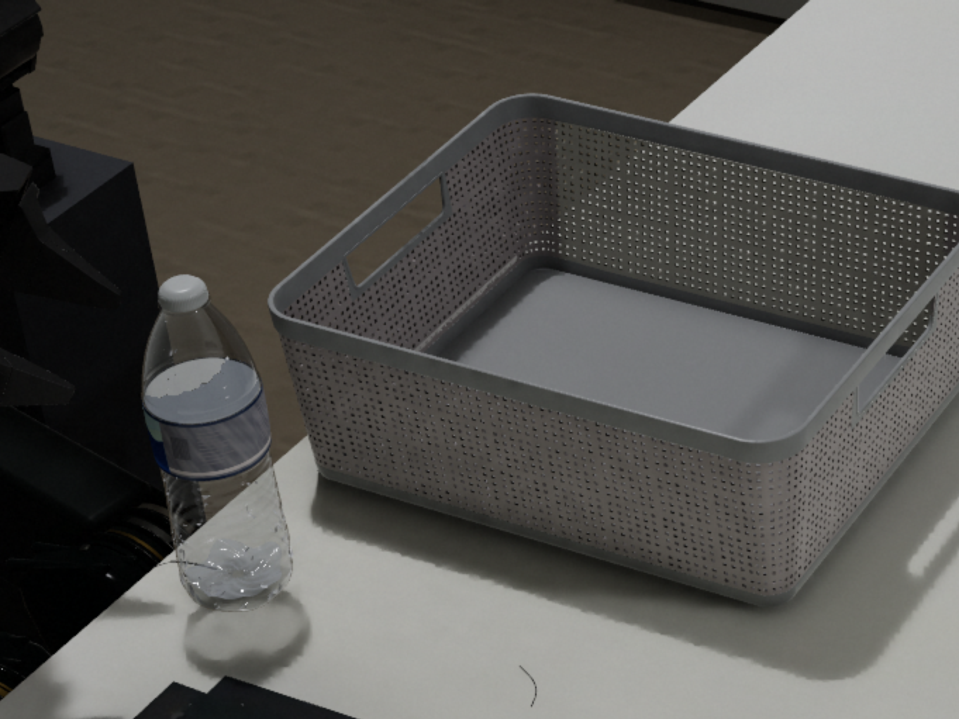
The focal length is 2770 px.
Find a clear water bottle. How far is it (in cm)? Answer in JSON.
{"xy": [190, 450], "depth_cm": 150.8}
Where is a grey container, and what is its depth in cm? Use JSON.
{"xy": [663, 369], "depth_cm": 175.5}
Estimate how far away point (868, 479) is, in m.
1.615
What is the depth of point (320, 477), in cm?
168.7
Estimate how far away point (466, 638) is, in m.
1.557
